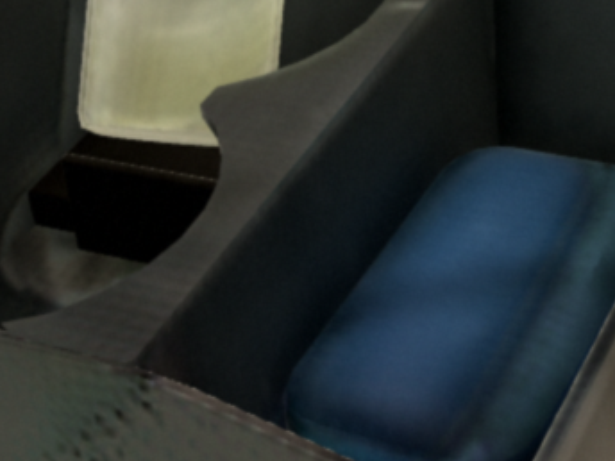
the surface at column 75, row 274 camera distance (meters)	0.360
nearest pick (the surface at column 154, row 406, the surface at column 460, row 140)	surface at column 154, row 406
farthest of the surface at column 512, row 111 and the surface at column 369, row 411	surface at column 512, row 111
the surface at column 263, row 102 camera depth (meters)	0.297
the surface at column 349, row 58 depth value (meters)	0.307
